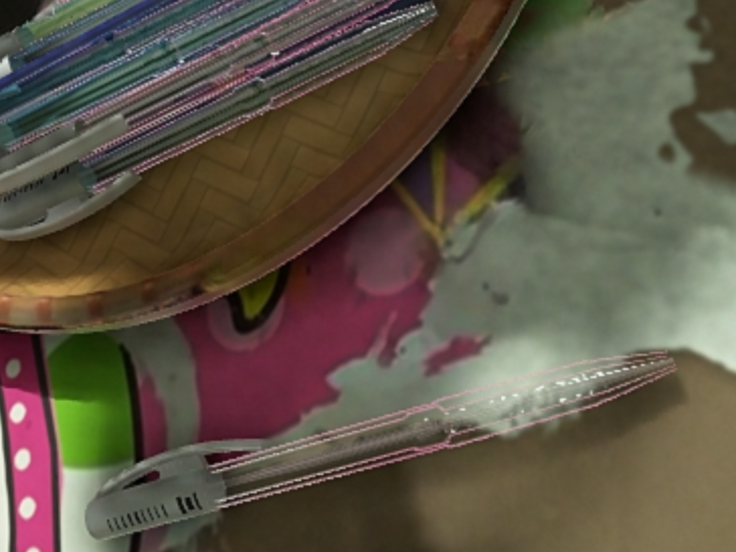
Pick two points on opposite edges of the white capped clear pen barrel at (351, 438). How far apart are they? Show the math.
Real size ≈ 14.1 cm
Edge pixels: (87, 508), (670, 355)
Size in the image = √((670 − 87)² + (508 − 355)²) = 603 px
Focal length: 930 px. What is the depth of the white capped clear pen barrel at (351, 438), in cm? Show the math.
Depth = focal length × real size / size in the image = 930 × 14.1 / 603 = 21.7 cm
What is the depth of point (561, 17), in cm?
23.3
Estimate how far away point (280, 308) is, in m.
0.236
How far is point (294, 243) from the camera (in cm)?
22.1
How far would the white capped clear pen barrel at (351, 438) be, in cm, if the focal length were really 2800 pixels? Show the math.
Depth = focal length × real size / size in the image = 2800 × 14.1 / 603 = 65.5 cm
